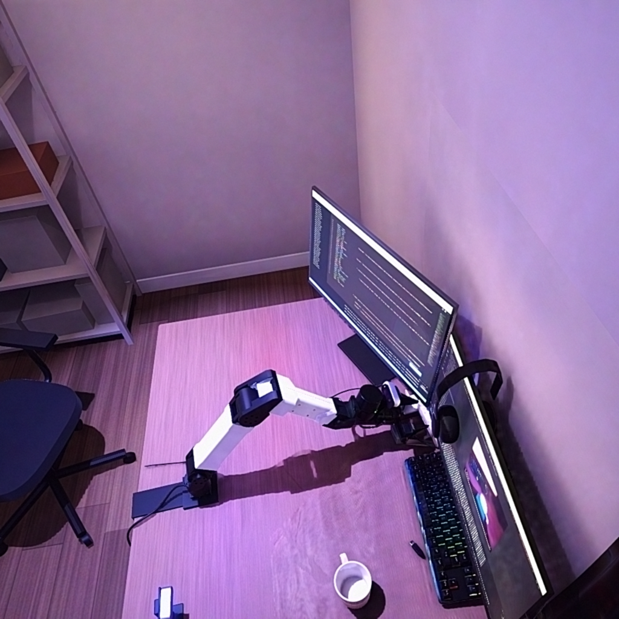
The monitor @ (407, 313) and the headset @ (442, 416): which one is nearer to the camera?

headset

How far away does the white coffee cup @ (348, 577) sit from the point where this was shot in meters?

1.19

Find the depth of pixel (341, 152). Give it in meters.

2.65

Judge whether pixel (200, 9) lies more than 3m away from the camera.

nope

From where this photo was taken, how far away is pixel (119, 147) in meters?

2.50

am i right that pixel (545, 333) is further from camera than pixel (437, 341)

nope

